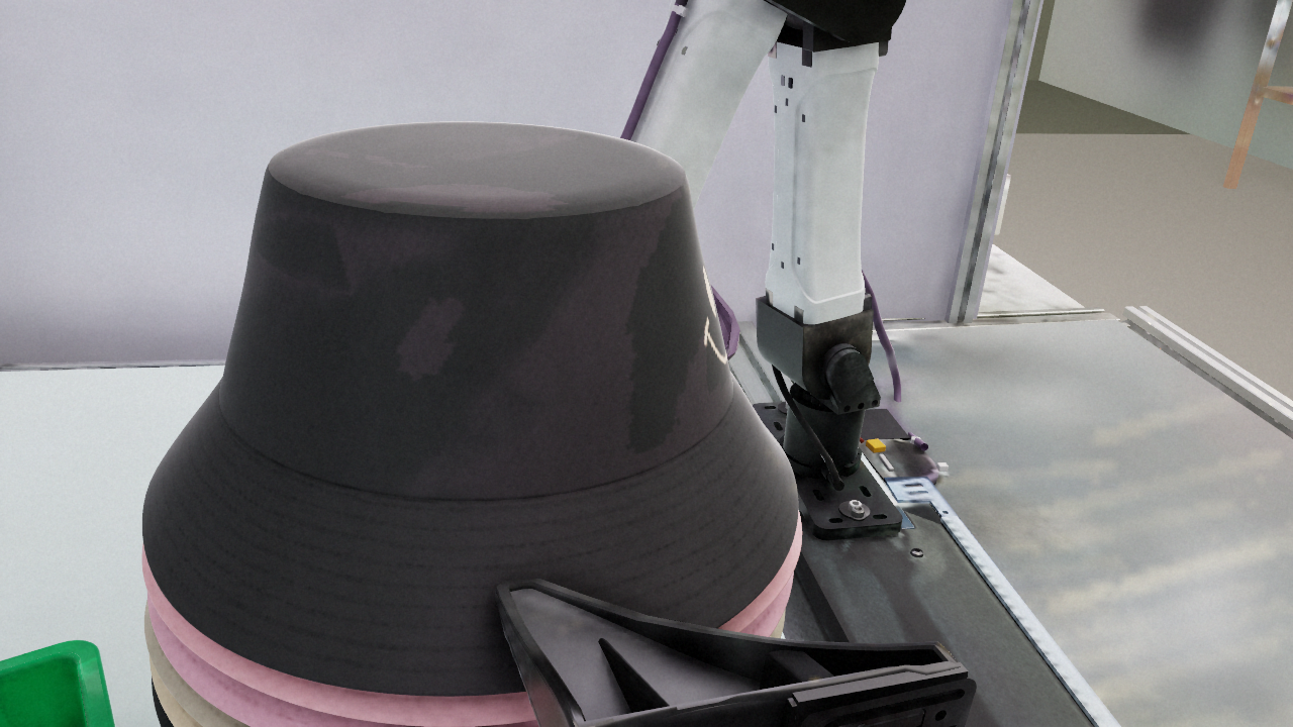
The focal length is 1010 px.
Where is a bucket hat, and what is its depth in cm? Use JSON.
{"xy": [339, 495], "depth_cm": 29.5}
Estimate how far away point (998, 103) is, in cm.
103.9
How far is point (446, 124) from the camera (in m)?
0.388
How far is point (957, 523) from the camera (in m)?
0.765
